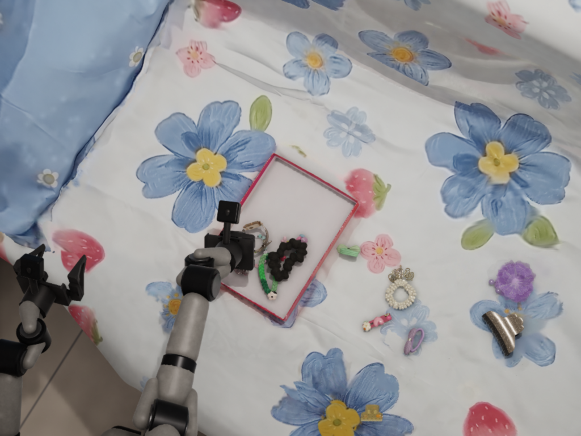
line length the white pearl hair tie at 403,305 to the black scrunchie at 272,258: 0.28m.
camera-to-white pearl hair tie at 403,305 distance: 2.47m.
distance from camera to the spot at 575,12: 2.03m.
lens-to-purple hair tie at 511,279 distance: 2.43m.
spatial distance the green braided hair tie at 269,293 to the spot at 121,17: 0.65m.
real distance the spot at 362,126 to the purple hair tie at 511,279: 0.44m.
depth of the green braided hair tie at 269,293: 2.53m.
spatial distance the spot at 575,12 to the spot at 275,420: 0.99m.
